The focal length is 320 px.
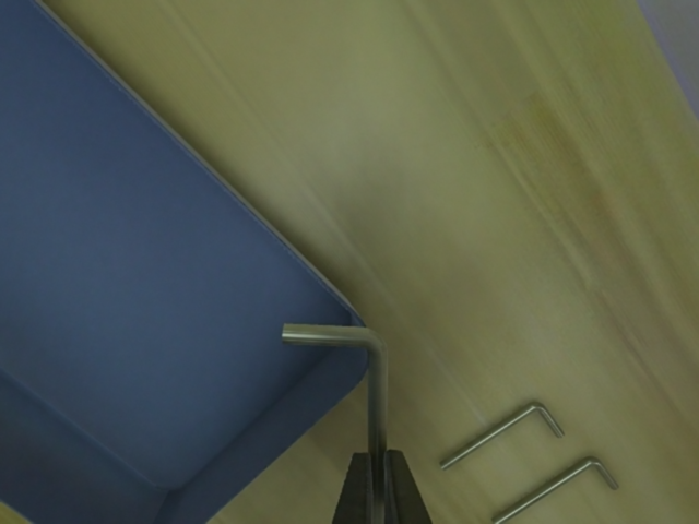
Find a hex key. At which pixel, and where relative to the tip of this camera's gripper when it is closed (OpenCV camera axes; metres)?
(532, 496), offset (0.105, 0.087, 0.109)

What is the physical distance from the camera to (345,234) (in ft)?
0.570

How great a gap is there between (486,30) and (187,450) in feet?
0.914

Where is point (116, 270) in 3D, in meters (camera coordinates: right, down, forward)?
(-0.124, 0.004, 0.172)

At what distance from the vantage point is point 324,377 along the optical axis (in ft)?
0.541

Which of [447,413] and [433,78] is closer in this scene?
[433,78]

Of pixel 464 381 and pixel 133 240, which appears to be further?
pixel 464 381

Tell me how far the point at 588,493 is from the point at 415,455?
0.377 ft

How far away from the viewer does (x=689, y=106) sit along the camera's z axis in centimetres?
16.6

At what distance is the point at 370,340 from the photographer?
0.082 m

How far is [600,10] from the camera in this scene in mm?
157

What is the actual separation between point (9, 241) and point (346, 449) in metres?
0.216

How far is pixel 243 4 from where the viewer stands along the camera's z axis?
154 millimetres

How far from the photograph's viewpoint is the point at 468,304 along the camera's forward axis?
182 millimetres

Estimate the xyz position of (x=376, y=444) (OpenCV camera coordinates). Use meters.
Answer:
(0.007, 0.049, 0.087)

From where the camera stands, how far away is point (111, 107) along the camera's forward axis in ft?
0.518

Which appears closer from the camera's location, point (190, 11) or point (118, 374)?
point (190, 11)

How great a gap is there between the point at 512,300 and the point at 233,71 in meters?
0.189
